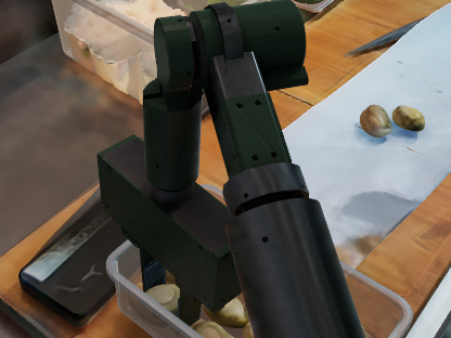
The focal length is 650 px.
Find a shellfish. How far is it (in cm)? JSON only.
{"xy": [409, 114], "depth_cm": 85.7}
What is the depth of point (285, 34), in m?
0.431
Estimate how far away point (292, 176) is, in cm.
38.8
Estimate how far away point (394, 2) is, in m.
1.134
